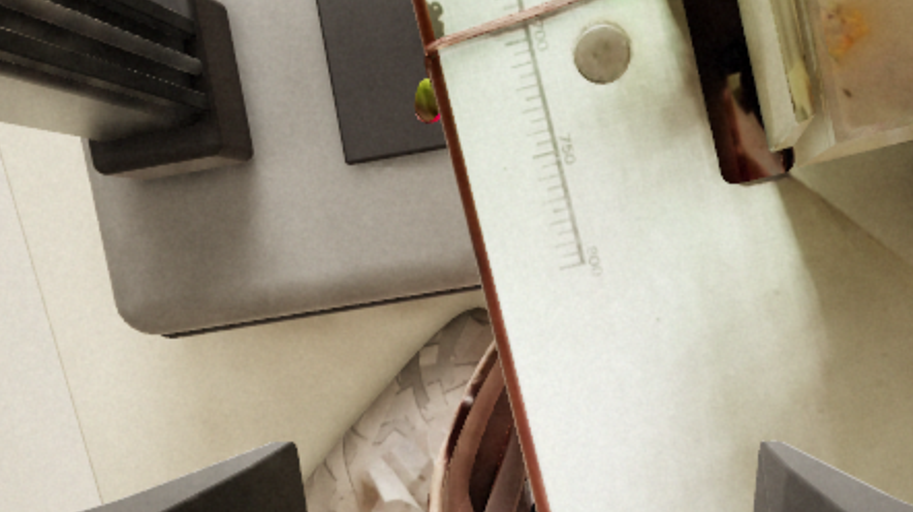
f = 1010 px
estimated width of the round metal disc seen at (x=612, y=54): 1 inch
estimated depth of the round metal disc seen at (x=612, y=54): 17 inches
